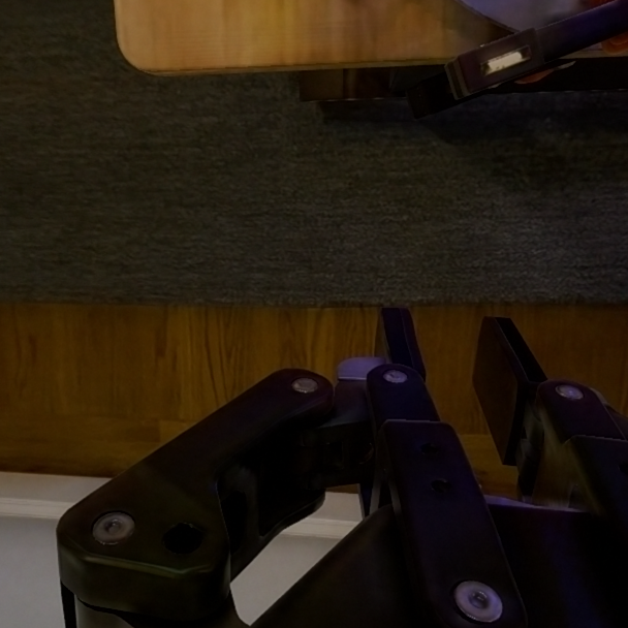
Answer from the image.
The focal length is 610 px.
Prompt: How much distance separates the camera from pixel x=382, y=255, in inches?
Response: 43.3

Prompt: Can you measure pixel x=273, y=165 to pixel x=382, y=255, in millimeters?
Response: 255

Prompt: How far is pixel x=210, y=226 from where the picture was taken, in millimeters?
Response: 1111

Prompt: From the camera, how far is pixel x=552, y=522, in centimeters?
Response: 9.3

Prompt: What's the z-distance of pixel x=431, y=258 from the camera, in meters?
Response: 1.095

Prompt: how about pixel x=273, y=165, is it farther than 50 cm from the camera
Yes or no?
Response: yes

